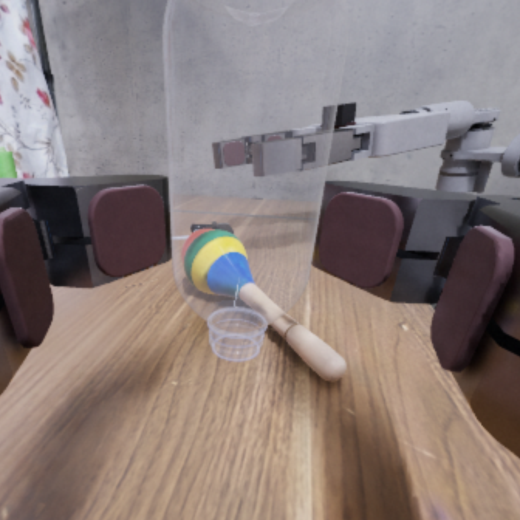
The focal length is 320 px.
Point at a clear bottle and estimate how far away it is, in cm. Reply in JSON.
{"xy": [271, 161], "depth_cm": 9.5}
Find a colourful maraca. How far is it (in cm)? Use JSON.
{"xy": [293, 335], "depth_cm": 20.7}
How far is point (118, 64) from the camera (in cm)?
78.1
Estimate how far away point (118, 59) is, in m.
0.777
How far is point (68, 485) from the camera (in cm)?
13.3
